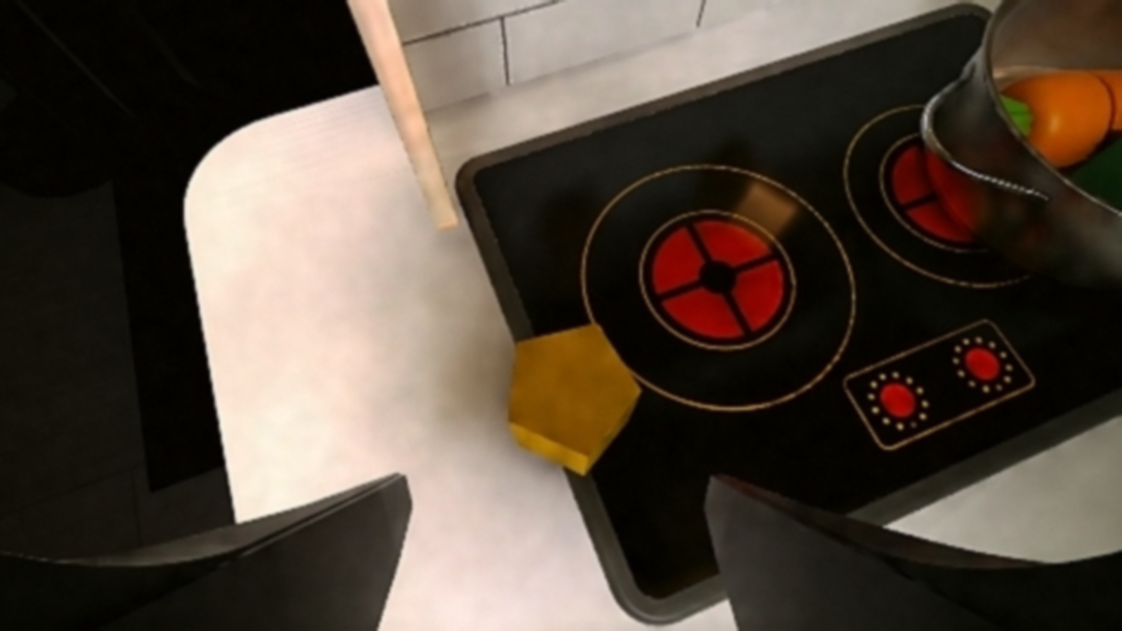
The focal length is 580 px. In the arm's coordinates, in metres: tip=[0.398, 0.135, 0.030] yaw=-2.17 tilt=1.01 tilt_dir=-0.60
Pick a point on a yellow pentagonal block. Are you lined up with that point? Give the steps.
Yellow pentagonal block: pixel (553, 373)
Spot straight below the gripper: (559, 510)
Offset right in the image ≈ -0.002 m
Offset up in the image ≈ 0.036 m
Image right, in the arm's axes = (cos(yaw), sin(yaw)) = (cos(-2.17), sin(-2.17)) = (-0.564, -0.826)
Image up, in the arm's axes = (-sin(yaw), cos(yaw)) = (0.826, -0.564)
Move = offset right * image right + offset up * image up = -0.002 * (-0.564, -0.826) + 0.036 * (0.826, -0.564) = (0.031, -0.019) m
Goal = tip + move = (0.398, 0.135) + (0.031, -0.019) = (0.429, 0.116) m
Length of the move = sqrt(0.031^2 + (-0.019)^2) = 0.036 m
Lined up (within 0.02 m)? 0.036 >= 0.02, so no
